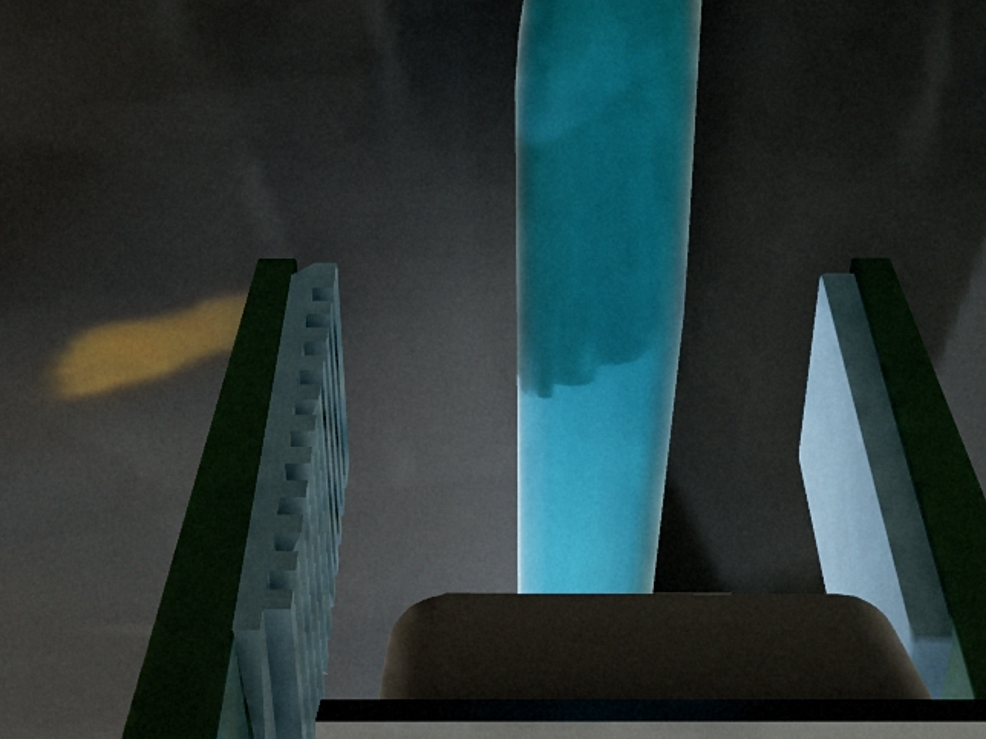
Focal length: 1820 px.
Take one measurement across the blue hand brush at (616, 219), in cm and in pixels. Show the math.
Physical size ≈ 1.4 cm
Opposite edges: (516, 214), (688, 223)
Apparent size = √((688 − 516)² + (223 − 214)²) = 172 px
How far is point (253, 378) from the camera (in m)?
0.153
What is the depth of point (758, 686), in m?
0.075
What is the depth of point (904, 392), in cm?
15.2
